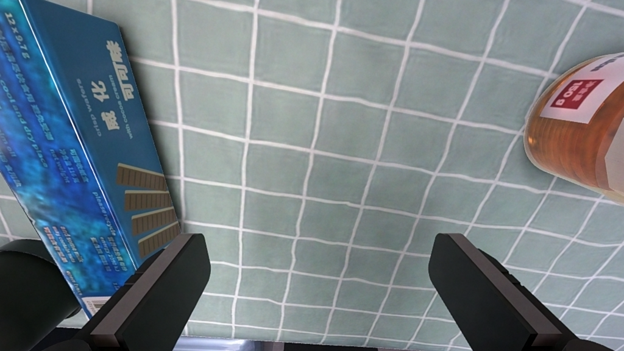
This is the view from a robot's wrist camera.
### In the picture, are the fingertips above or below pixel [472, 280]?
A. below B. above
B.

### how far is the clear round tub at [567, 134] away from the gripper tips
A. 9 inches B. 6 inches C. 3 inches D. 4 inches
B.

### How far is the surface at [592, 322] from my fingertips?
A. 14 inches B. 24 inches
A.

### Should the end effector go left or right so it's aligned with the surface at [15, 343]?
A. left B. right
A.

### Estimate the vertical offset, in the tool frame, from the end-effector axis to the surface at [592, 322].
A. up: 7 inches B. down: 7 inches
B.

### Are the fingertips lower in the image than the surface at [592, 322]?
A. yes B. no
B.

